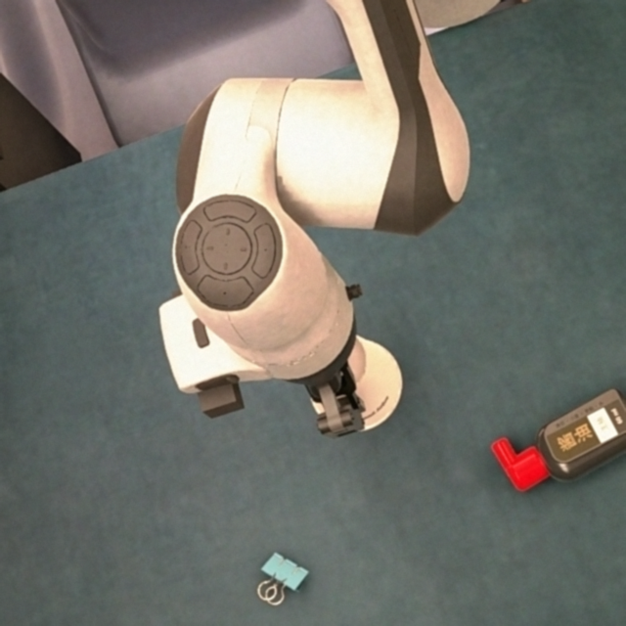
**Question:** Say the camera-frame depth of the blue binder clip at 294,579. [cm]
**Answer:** Depth: 170 cm.

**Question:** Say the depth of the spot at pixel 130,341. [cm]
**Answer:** Depth: 180 cm.

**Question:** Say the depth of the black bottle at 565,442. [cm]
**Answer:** Depth: 166 cm.

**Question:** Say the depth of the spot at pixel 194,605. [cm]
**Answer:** Depth: 173 cm.

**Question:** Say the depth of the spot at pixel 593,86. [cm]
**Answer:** Depth: 177 cm.

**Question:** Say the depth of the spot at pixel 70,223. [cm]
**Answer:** Depth: 184 cm.

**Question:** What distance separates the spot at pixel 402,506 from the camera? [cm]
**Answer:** About 171 cm.

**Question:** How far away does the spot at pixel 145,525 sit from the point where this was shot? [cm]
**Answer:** Somewhere near 175 cm.

